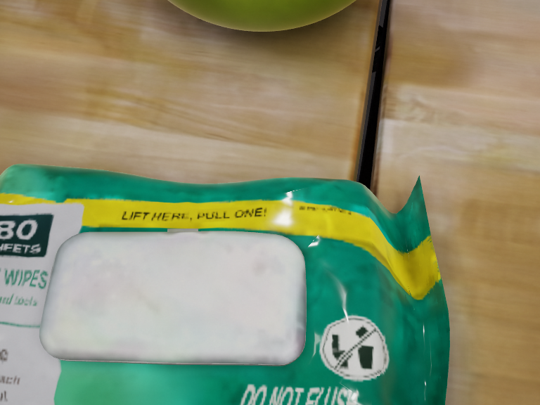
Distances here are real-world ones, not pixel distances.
direct distance point (187, 100)–point (470, 174)	7 inches
camera-to-point (372, 222) distance	16 inches
depth at point (238, 199)	16 inches
point (451, 341) or point (220, 119) nearer camera	Point (451, 341)
point (94, 380) observed depth	14 inches
range to point (470, 174)	19 inches
sensor-to-point (187, 100) distance	20 inches
